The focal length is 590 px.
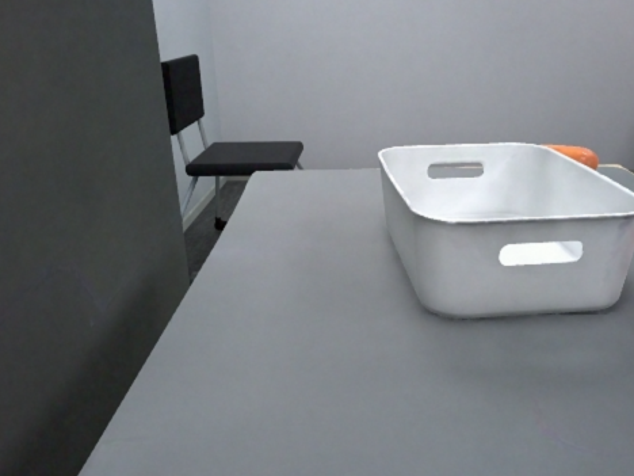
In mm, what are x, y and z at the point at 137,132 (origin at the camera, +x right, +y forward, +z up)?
(-274, 937, 162)

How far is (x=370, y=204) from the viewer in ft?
2.648

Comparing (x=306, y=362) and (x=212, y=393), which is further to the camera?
(x=306, y=362)

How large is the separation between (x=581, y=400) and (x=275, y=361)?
21.9 centimetres

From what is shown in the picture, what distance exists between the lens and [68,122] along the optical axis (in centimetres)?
71.5

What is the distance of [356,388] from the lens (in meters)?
0.414

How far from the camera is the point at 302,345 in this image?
0.472 meters

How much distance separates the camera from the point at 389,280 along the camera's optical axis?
1.896 ft

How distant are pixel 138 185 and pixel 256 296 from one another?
18.11 inches

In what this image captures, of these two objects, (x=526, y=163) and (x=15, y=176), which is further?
(x=526, y=163)

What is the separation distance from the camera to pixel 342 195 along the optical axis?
847 millimetres

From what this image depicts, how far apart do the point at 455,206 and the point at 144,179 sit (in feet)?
1.653

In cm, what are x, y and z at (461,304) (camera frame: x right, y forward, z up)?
(12.0, 48.7, -5.5)

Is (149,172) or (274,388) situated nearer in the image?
(274,388)

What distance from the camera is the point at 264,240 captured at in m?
0.691

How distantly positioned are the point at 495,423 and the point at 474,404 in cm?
2.2

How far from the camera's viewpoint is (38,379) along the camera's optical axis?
25.15 inches

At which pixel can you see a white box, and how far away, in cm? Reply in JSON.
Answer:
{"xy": [542, 255], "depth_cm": 61.4}
